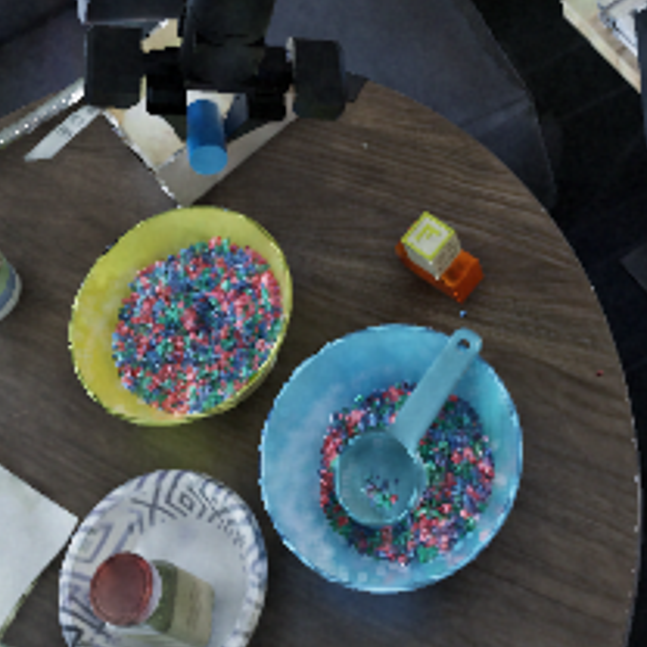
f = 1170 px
- What's the depth to the blue bowl located at (396, 359)?
Options: 28 centimeters | 58 centimeters | 84 centimeters | 40 centimeters
- 84 centimeters
- The yellow bowl located at (94, 343) vs the surface at (1, 110), which is nearer the lens?
Options: the yellow bowl located at (94, 343) | the surface at (1, 110)
- the yellow bowl located at (94, 343)
- The blue cylinder block located at (206, 129) — depth?
Options: 87 centimeters | 46 centimeters | 24 centimeters
- 87 centimeters
- What is the distance between the camera and the surface at (645, 281)?
Options: 187 centimeters | 385 centimeters
- 187 centimeters
- What distance separates the surface at (250, 449) from the camera?
Options: 62 centimeters | 89 centimeters
- 89 centimeters
- What's the length of the vector from the blue bowl located at (396, 359) to the surface at (265, 461)?
Options: 21 centimeters | 12 centimeters
- 12 centimeters
